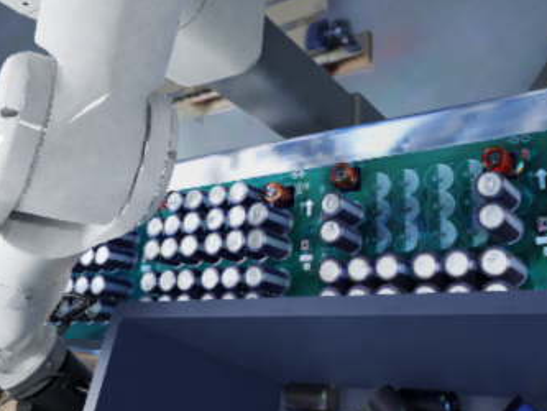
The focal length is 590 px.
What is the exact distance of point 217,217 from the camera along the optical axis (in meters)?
0.889

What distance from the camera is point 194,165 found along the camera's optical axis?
3.395 feet

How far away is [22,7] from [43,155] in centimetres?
35.7

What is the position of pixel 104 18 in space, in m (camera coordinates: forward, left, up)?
(0.347, 0.102, 0.112)

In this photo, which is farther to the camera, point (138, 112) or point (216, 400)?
point (216, 400)

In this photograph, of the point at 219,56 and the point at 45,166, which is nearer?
the point at 45,166

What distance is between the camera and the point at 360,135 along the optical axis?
85.7 cm

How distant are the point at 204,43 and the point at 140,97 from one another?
34.4 cm

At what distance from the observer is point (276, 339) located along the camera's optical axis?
1.836ft

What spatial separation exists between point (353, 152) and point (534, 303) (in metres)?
0.500

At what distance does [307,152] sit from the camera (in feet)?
2.963

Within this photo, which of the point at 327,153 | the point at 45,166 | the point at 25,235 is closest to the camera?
the point at 45,166

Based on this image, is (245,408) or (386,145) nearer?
(245,408)

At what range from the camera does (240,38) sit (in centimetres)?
70.9

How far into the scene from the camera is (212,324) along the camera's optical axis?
54.6 centimetres

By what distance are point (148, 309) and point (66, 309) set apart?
519mm

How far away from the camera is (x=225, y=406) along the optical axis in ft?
2.289

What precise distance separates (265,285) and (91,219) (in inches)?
18.19

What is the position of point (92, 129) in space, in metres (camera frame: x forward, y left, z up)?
(0.347, 0.107, 0.046)

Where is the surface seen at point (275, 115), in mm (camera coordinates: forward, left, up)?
(908, -2, 140)

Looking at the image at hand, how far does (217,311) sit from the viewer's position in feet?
1.704

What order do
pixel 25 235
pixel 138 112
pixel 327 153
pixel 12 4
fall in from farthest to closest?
pixel 327 153 → pixel 12 4 → pixel 25 235 → pixel 138 112

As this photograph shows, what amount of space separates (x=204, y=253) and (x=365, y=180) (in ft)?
0.892
